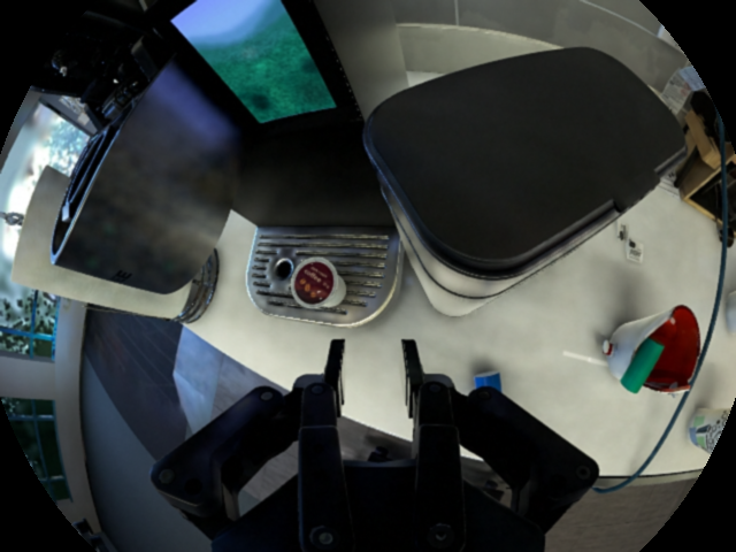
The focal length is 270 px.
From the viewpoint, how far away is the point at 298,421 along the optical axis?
0.09 m

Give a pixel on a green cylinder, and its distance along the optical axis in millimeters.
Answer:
(634, 380), 166 millimeters

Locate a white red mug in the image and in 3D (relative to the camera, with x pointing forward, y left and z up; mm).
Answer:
(619, 360), at (203, -295, -99)

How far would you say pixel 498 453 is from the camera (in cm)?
8.0

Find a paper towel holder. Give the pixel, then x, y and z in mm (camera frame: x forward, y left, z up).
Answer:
(214, 288), at (393, 255, -20)

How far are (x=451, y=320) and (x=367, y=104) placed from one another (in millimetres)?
243

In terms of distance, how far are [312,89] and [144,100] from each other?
0.09 meters

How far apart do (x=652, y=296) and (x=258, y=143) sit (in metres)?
0.51

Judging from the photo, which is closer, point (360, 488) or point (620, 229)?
point (360, 488)

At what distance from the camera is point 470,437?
0.09m

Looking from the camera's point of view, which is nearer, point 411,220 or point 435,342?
point 411,220

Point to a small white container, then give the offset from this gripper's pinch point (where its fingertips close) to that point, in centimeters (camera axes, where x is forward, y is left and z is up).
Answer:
(317,280), offset (11.4, 5.2, 3.8)

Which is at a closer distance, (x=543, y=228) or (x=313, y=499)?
(x=313, y=499)

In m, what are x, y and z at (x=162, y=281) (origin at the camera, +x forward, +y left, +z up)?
(0.132, 0.128, -0.003)

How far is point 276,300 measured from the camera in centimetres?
31.3

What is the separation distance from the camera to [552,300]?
0.27 metres

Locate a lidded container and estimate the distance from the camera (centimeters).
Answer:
[495,171], 10.2 centimeters

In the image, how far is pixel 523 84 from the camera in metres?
0.11

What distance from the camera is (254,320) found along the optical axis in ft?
1.20

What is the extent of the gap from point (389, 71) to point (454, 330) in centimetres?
28.3

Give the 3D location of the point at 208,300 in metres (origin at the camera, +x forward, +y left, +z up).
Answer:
(0.390, 0.266, -0.041)

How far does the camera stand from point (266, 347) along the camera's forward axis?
0.35 metres
